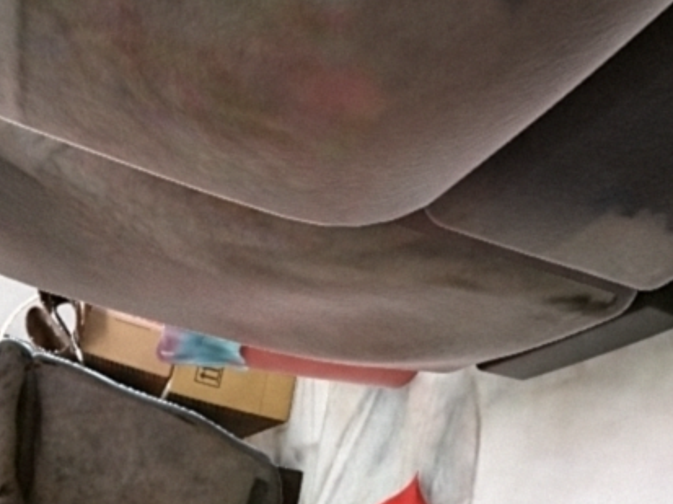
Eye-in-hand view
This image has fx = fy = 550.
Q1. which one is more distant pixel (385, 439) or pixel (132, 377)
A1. pixel (132, 377)

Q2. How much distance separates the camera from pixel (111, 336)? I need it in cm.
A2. 102.1

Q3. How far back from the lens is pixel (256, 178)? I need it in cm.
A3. 16.6

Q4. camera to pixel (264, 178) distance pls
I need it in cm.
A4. 16.5

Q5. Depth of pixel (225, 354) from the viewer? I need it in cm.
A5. 58.4

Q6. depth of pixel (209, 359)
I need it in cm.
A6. 58.8

